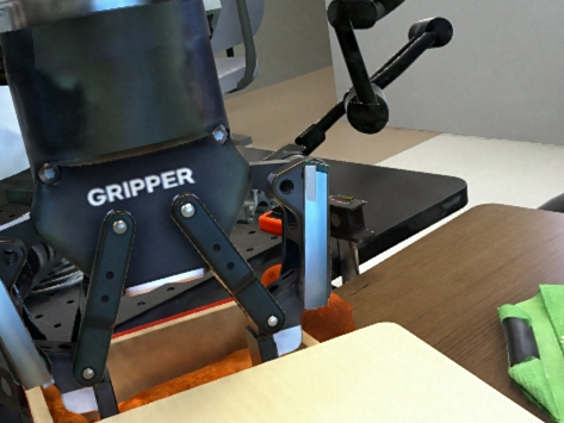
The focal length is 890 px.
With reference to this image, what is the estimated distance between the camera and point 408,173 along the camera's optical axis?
0.815 meters

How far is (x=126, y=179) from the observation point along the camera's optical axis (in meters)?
0.325

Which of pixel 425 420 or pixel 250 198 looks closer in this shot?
pixel 425 420

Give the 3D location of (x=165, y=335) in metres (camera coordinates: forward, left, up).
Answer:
(0.408, 0.054, -0.057)

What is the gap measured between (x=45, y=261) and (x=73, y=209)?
0.328 m

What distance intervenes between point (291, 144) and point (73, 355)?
23.98 inches

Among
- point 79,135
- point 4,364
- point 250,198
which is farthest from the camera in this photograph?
point 250,198

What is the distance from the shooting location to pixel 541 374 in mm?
469

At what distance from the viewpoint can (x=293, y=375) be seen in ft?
1.001

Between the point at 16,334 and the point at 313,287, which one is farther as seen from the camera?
the point at 313,287

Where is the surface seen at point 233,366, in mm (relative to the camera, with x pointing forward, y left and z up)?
(394, 22, -69)

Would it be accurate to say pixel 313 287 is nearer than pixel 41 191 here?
No

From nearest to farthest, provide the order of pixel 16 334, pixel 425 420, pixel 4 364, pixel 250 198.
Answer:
pixel 425 420
pixel 16 334
pixel 4 364
pixel 250 198

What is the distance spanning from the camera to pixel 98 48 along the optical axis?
0.290 metres

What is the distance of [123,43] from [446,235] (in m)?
0.445

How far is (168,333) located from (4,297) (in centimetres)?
10.7

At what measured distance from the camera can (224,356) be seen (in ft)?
1.382

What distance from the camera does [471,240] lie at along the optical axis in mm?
676

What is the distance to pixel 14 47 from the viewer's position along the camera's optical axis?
299 mm

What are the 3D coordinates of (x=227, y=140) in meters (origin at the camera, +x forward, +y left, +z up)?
(0.336, 0.021, 0.027)

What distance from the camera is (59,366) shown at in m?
0.332

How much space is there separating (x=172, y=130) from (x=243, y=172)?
0.142 ft
